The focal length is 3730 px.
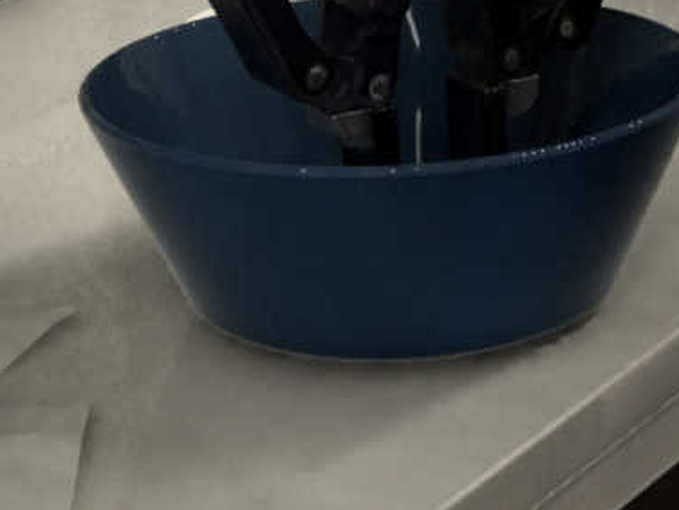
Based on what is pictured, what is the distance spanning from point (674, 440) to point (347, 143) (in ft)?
0.412

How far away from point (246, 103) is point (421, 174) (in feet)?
0.523

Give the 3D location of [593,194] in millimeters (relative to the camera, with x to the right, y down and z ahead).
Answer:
(67, -16, 994)

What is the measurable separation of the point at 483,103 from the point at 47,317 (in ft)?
0.460

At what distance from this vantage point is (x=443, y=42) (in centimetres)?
112.5

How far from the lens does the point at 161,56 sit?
1095 millimetres

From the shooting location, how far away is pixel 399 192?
38.08 inches

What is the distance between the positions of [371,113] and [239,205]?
0.157 ft

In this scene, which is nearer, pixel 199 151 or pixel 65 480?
pixel 65 480

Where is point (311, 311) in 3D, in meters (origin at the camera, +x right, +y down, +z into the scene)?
(-0.008, 0.015, 1.002)

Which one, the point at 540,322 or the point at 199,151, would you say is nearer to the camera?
the point at 540,322

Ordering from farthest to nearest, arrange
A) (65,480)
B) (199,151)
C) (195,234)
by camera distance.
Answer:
1. (199,151)
2. (195,234)
3. (65,480)

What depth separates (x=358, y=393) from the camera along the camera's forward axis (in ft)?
3.277

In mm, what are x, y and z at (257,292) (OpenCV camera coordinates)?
(-22, 10, 1006)

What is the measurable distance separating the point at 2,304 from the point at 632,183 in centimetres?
19.1

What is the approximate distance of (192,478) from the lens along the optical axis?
948mm

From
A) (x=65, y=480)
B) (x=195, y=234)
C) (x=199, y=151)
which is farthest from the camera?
(x=199, y=151)

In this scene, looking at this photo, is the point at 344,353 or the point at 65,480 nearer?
the point at 65,480

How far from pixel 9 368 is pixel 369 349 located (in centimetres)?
10.2

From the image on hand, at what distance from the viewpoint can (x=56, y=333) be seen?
1.055 meters

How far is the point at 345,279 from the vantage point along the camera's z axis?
99.0cm

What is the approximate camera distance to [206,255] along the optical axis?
1009mm

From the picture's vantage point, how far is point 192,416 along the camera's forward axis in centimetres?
98.9
